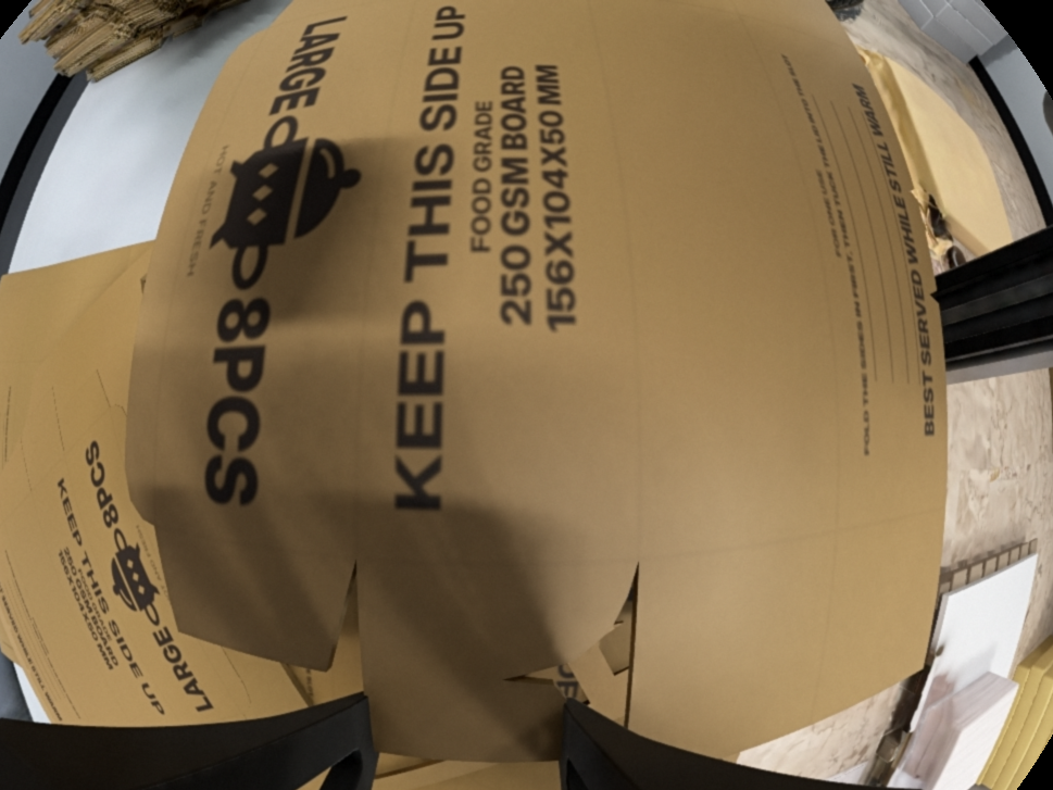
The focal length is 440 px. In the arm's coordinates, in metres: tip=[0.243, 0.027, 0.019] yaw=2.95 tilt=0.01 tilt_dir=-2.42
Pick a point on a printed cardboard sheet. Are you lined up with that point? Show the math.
Printed cardboard sheet: pixel (61, 288)
Spot straight below the gripper: (481, 612)
Offset right in the picture ≈ -0.261 m
Offset up in the picture ≈ 0.149 m
Picture right, in the arm's axes = (cos(yaw), sin(yaw)) = (cos(2.95), sin(2.95)) = (-0.982, 0.190)
Picture up, in the arm's axes = (-sin(yaw), cos(yaw)) = (-0.190, -0.982)
Move = offset right · picture right + offset up · picture up = -0.261 · (-0.982, 0.190) + 0.149 · (-0.190, -0.982) = (0.228, -0.196) m
New position = tip + move = (0.243, 0.027) + (0.228, -0.196) = (0.471, -0.169) m
Length of the move = √(0.228² + (-0.196)²) = 0.301 m
Lined up (within 0.02 m)? 0.301 ≥ 0.02, so no
